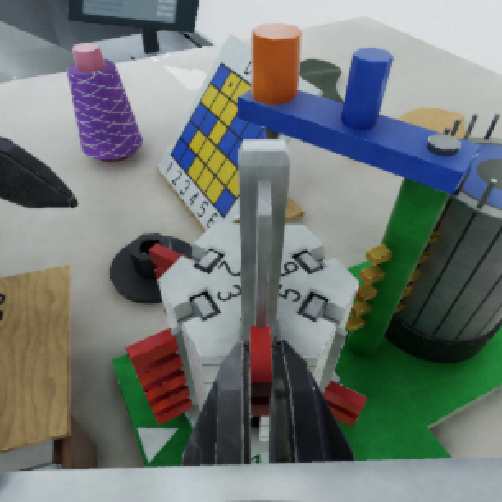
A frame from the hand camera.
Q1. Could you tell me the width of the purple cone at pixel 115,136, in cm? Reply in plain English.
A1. The purple cone at pixel 115,136 measures 5.4 centimeters across.

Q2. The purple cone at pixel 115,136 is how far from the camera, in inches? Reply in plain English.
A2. Measured from the camera, the purple cone at pixel 115,136 is 15.8 inches away.

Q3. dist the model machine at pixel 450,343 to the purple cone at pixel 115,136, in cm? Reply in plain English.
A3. The Euclidean distance from the model machine at pixel 450,343 to the purple cone at pixel 115,136 measures 35.7 centimeters.

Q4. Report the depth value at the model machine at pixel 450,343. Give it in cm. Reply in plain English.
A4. Seen from the camera, the model machine at pixel 450,343 lies at a depth of 23.9 centimeters.

